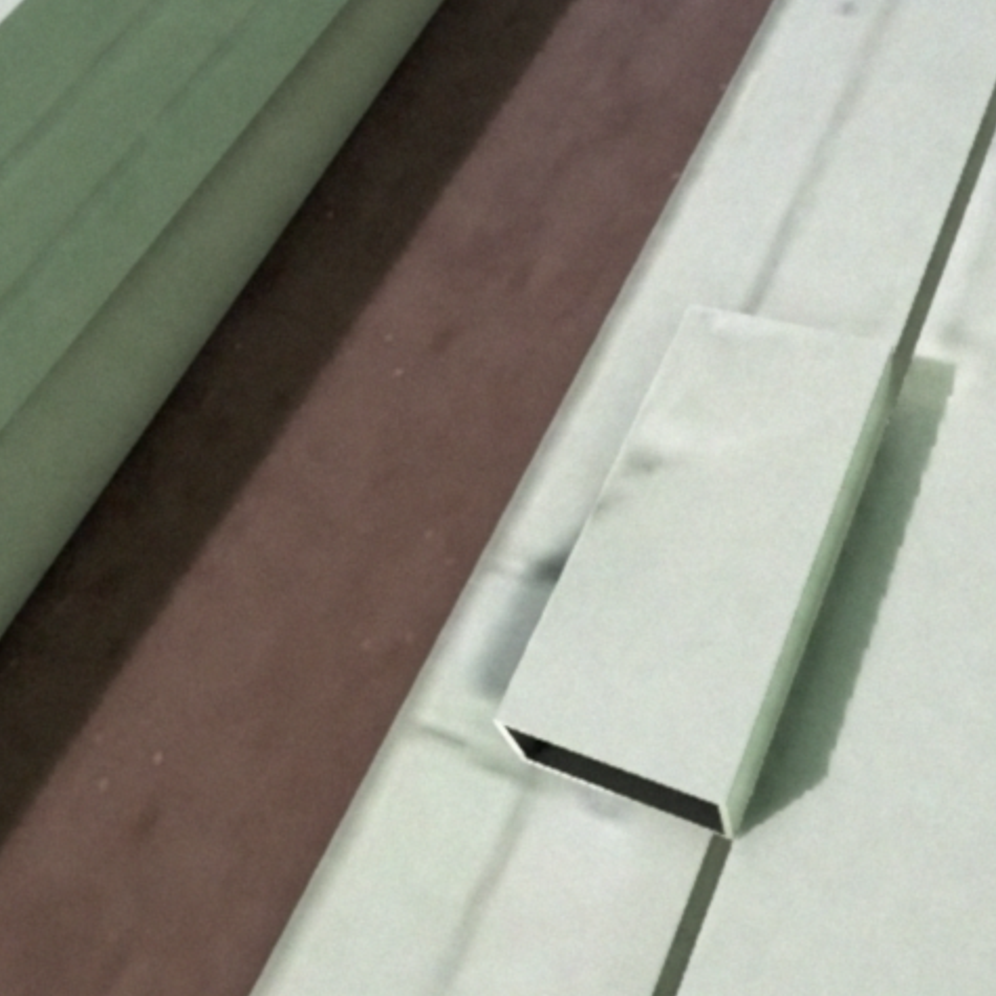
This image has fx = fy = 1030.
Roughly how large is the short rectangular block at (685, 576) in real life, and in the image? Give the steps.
Real size ≈ 9.3 cm
Endpoints: (608, 792), (777, 320)
Size in pixels = √((777 - 608)² + (792 - 320)²) = 501 px
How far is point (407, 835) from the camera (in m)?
0.18
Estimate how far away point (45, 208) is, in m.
0.24
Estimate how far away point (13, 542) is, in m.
0.26
